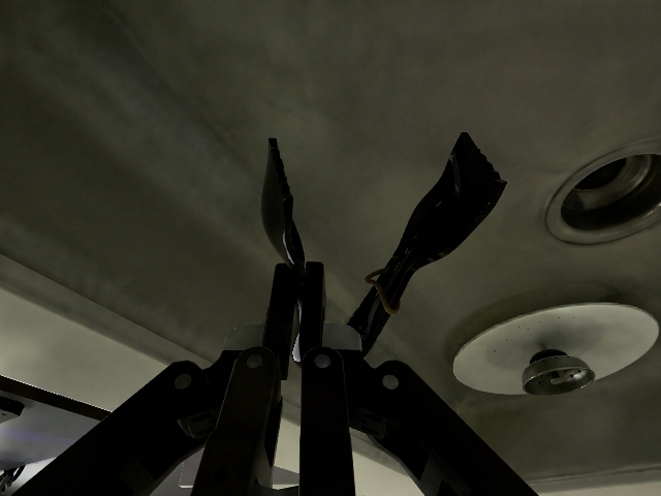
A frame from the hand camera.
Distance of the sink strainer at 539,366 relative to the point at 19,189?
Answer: Approx. 19.5 in.
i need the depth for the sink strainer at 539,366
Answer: Approx. 17.4 in.
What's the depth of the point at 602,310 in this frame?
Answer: Approx. 16.4 in.
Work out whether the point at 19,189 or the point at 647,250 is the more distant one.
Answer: The point at 647,250.
